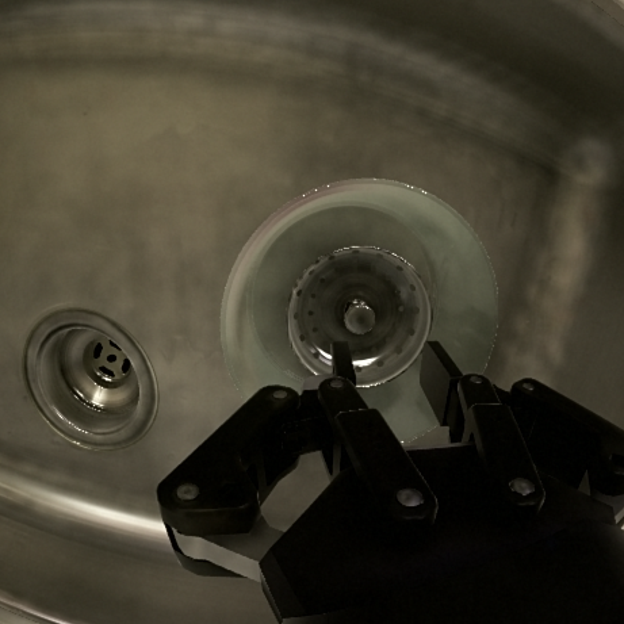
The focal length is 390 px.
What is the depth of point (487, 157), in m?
0.24
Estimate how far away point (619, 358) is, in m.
0.21
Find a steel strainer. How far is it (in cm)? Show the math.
Location: (355, 309)
Edges: (291, 293), (428, 336)
Size in pixels = sqrt((428 - 291)^2 + (336 - 293)^2) = 144 px
True size ≈ 8.1 cm
Distance = focal length * true size / size in pixels = 390 * 8.1 / 144 = 21.9 cm
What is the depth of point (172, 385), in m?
0.27
